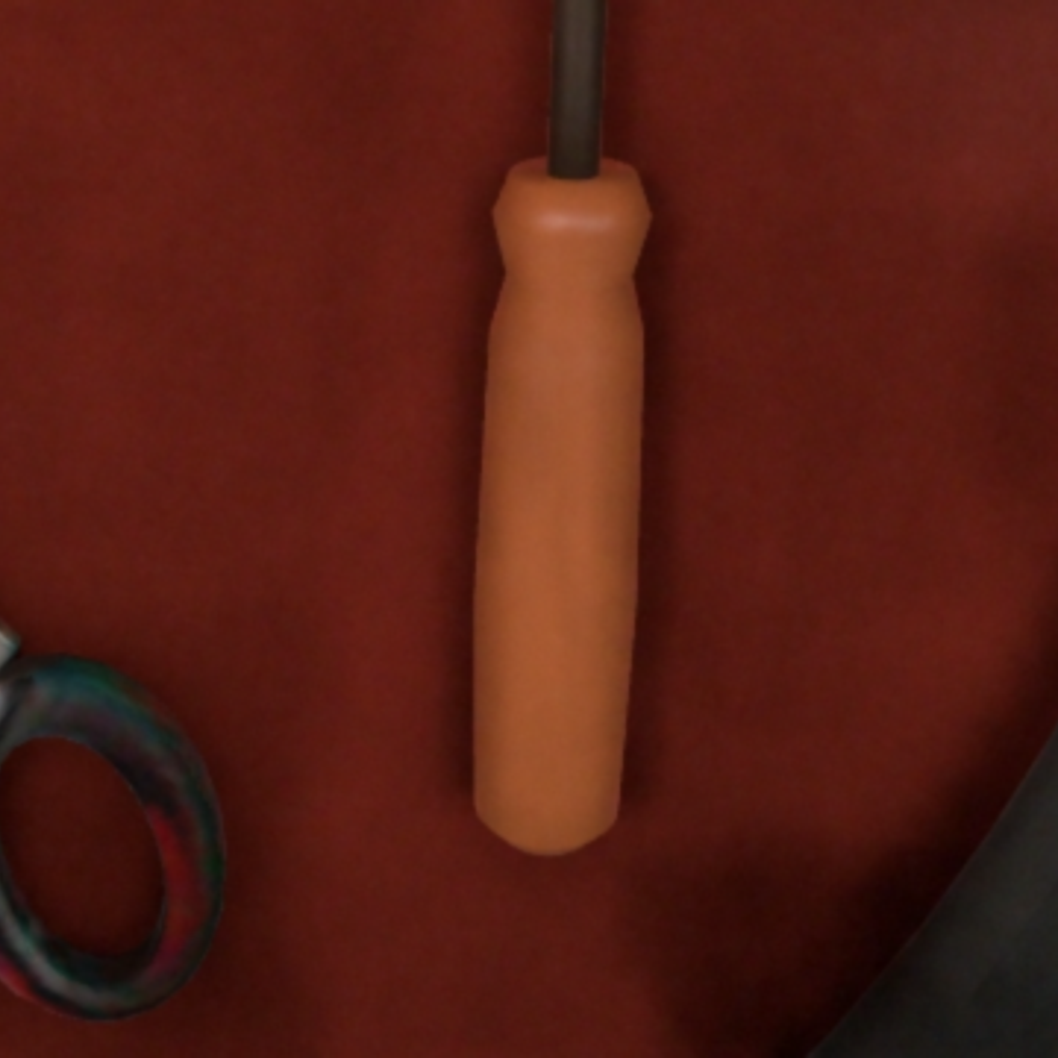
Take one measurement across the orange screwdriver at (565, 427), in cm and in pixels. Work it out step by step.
True size ≈ 1.5 cm
Edge pixels: (485, 424), (640, 430)
Size in the image = √((640 − 485)² + (430 − 424)²) = 155 px
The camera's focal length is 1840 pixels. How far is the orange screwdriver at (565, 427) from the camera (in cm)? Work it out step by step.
Depth = focal length × true size / size in the image = 1840 × 1.5 / 155 = 17.8 cm
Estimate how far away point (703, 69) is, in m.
0.177
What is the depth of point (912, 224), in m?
0.185
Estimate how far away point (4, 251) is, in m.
0.183
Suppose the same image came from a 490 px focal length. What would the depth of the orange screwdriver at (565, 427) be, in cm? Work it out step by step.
Depth = focal length × true size / size in the image = 490 × 1.5 / 155 = 4.7 cm
